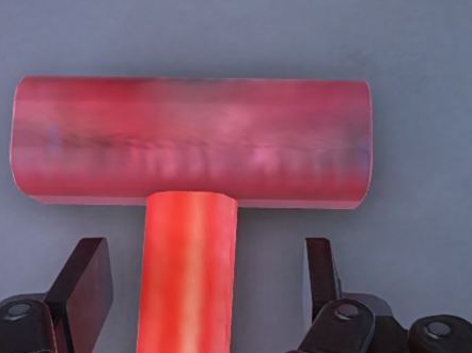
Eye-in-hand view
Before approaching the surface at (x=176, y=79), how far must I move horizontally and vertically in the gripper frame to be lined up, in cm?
0.8 cm left / 5.0 cm up
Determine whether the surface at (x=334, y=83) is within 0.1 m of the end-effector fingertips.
yes
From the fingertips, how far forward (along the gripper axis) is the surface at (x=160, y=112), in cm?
0.6 cm
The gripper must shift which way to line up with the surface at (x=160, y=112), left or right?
left
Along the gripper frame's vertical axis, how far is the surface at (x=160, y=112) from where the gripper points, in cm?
4.3 cm up
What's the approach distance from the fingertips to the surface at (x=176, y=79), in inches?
0.6 in
